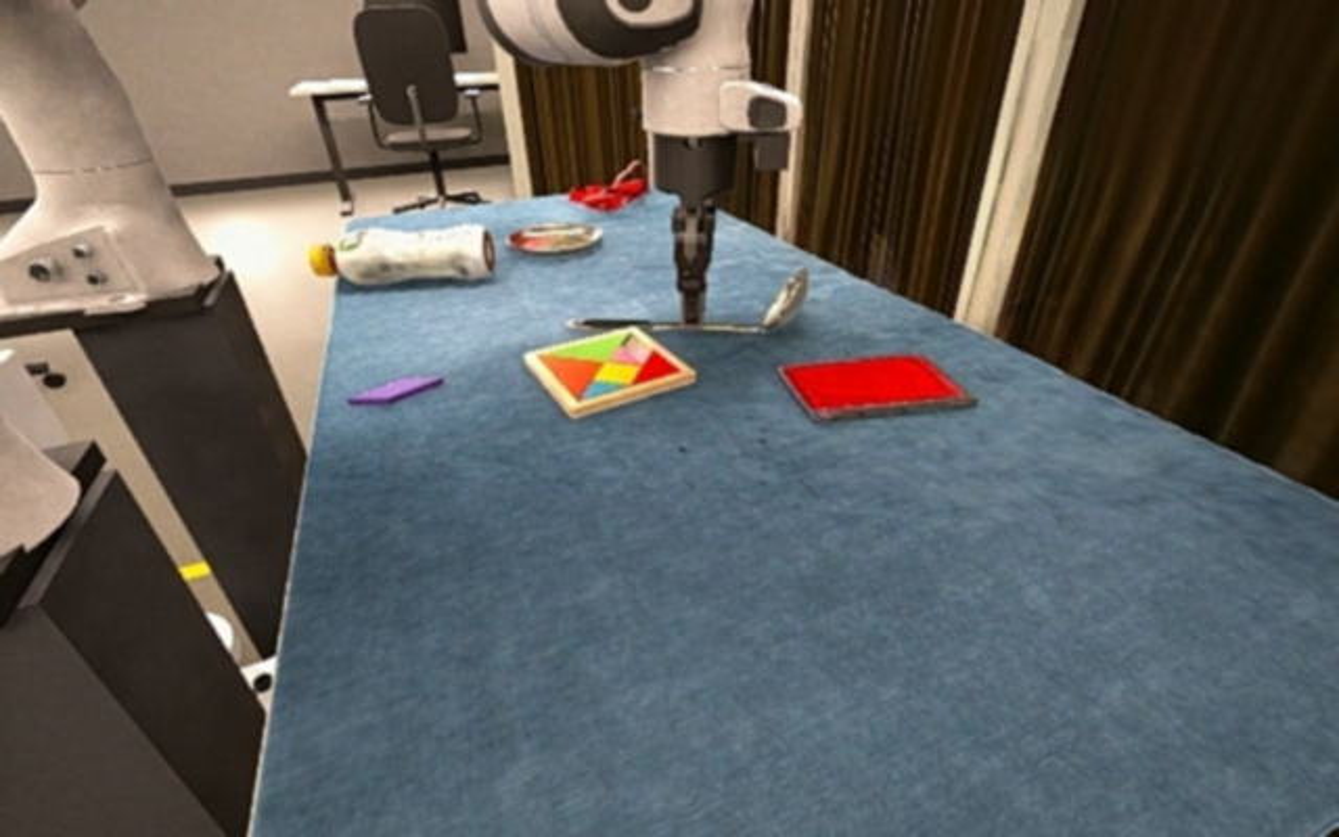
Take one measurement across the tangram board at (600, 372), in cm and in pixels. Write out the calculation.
Real span ~ 11.7 cm
Edges: (545, 387), (671, 355)
Span in the image = sqrt((671 - 545)**2 + (387 - 355)**2) = 130 px
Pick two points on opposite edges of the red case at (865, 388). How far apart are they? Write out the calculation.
Real span ~ 13.9 cm
Edges: (788, 395), (956, 380)
Span in the image = sqrt((956 - 788)**2 + (395 - 380)**2) = 169 px
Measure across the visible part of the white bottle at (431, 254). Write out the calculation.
Real span ~ 19.3 cm
Edges: (328, 259), (493, 252)
Span in the image = sqrt((493 - 328)**2 + (259 - 252)**2) = 165 px
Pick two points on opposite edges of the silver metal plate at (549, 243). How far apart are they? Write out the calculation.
Real span ~ 13.0 cm
Edges: (506, 240), (597, 240)
Span in the image = 597 - 506 = 91 px
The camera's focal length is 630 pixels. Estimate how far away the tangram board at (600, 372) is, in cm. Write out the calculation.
Depth = focal length * real span / span in the image = 630 * 11.7 / 130 = 56.7 cm
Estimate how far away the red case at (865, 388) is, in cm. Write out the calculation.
Depth = focal length * real span / span in the image = 630 * 13.9 / 169 = 51.8 cm
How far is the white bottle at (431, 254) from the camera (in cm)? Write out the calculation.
Depth = focal length * real span / span in the image = 630 * 19.3 / 165 = 73.7 cm
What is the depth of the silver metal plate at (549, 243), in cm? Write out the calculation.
Depth = focal length * real span / span in the image = 630 * 13.0 / 91 = 90.0 cm
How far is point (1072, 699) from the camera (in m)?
0.28
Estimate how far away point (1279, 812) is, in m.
0.24
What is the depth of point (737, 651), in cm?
30.9
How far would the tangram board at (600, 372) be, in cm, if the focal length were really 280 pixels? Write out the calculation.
Depth = focal length * real span / span in the image = 280 * 11.7 / 130 = 25.2 cm
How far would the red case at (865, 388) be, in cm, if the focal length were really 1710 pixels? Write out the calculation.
Depth = focal length * real span / span in the image = 1710 * 13.9 / 169 = 140.6 cm
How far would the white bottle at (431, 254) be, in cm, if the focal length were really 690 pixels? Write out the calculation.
Depth = focal length * real span / span in the image = 690 * 19.3 / 165 = 80.7 cm
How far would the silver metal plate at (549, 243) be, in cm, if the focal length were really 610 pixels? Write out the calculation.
Depth = focal length * real span / span in the image = 610 * 13.0 / 91 = 87.1 cm
